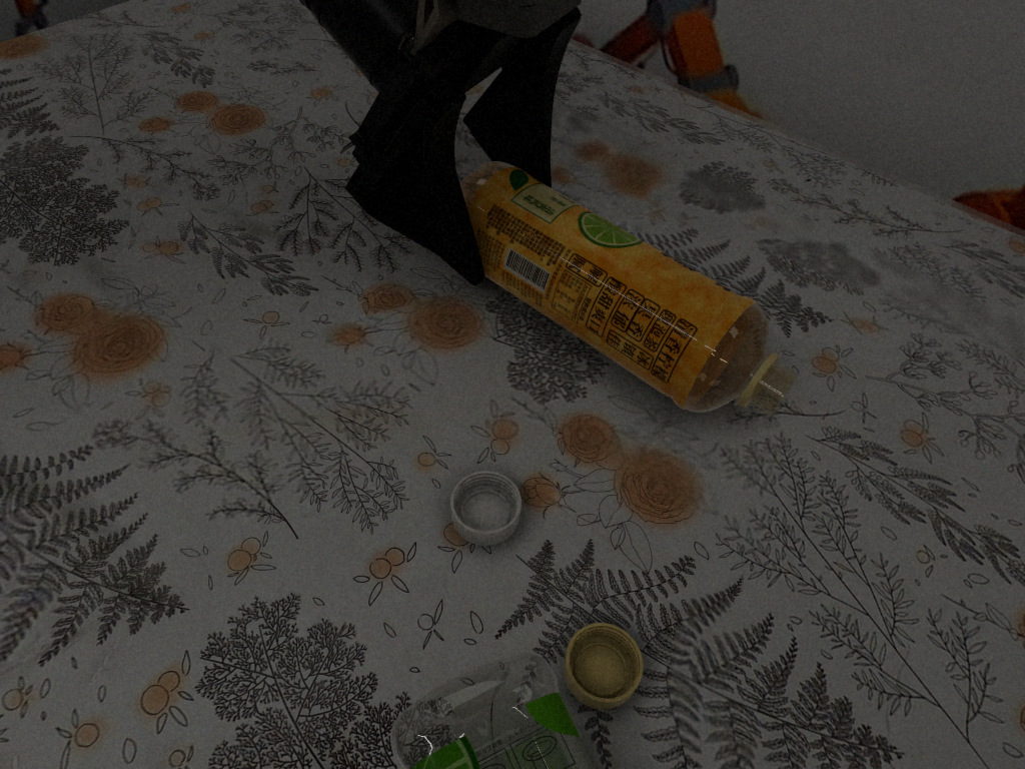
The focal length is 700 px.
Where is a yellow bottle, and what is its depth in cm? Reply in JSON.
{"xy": [647, 326], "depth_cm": 33.7}
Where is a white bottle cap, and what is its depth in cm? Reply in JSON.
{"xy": [498, 513], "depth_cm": 32.5}
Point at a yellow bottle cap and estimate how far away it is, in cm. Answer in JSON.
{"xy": [596, 659], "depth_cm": 28.5}
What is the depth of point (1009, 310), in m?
0.432
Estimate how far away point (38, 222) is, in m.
0.439
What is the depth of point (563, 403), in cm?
37.0
